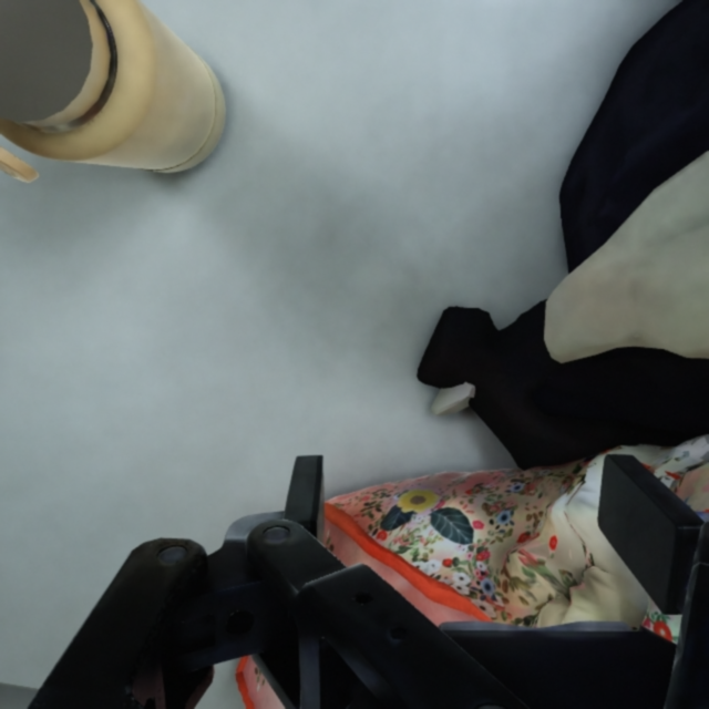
For alignment with the black cloth located at (550, 404), would you move the gripper left or right?
Answer:
Right, that's it.
Give the depth of the black cloth located at (550, 404) relative to the camera.
Answer:
I'd say 476 millimetres.
How much do I need to move up or down, in my own frame, to center the gripper on the surface at (507, 525)?
Answer:
You need 154 millimetres down.
Which one are the fingertips closer to: the surface at (430, 109) or the surface at (51, 337)?
Answer:
It would be the surface at (430, 109).
L/R offset to the surface at (507, 525) from the tips?
Answer:
Roughly 83 millimetres to the right for the surface at (507, 525).
How far is it, along the gripper's heading, from the fingertips to the surface at (507, 525)?
Answer:
241 millimetres or so.
